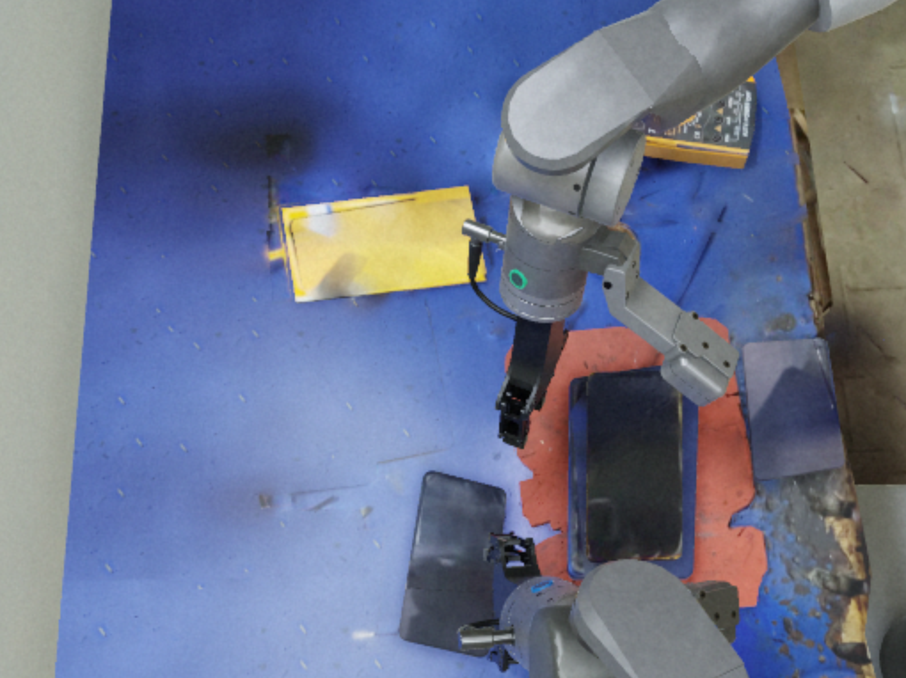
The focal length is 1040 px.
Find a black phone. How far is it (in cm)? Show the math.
Location: (615, 437)
Edge pixels: (586, 466), (681, 466)
Size in pixels = 681 − 586 = 95 px
True size ≈ 7.8 cm
Depth = focal length × true size / size in pixels = 1040 × 7.8 / 95 = 85.4 cm
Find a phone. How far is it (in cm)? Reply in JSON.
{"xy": [580, 386], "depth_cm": 87.8}
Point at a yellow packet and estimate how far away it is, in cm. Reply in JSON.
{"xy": [404, 224], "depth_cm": 94.0}
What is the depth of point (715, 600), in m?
0.66
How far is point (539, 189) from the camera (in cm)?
59.9
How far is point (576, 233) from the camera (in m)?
0.63
